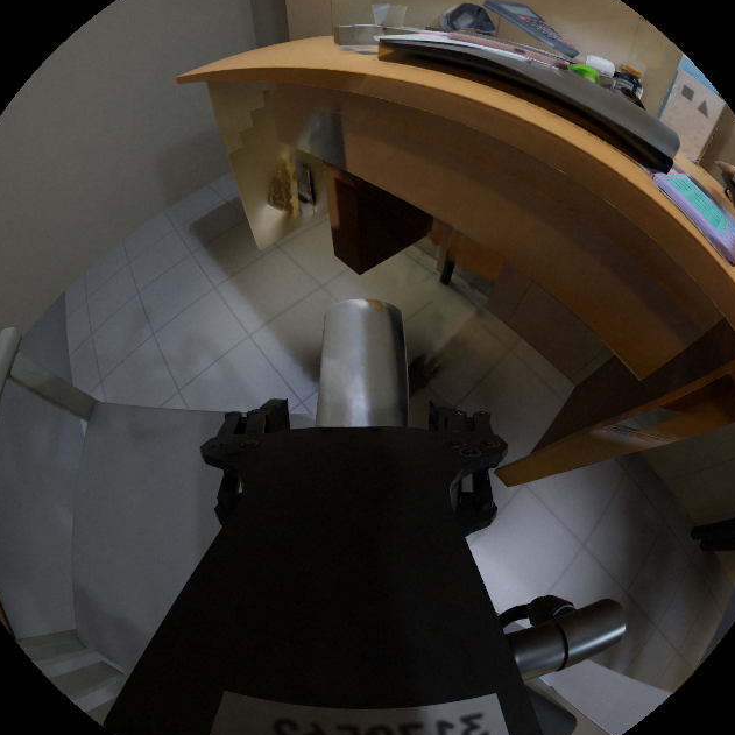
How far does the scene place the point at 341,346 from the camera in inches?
6.35

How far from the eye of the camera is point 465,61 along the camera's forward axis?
0.170 m

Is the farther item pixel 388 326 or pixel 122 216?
pixel 122 216

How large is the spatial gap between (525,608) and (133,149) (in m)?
1.964

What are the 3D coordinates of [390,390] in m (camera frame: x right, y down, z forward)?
(0.011, 0.011, 0.151)

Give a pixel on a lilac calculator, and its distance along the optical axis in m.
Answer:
(661,183), 0.113 m

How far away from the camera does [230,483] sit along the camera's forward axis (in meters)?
0.093

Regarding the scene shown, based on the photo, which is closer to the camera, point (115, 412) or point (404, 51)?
point (404, 51)

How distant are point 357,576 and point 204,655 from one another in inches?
0.93

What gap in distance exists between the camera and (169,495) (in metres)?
0.312

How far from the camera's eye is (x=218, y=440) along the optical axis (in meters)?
0.085

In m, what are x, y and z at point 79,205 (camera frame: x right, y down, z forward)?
(-1.522, -0.857, 0.947)

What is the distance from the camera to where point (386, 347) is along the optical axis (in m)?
0.161

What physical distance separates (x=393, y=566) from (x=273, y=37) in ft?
6.257

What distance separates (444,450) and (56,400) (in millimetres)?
513

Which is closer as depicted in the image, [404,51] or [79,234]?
[404,51]

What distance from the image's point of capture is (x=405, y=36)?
237 millimetres

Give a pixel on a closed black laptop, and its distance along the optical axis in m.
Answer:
(516, 80), 0.155 m

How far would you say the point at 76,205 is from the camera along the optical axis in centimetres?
93.0
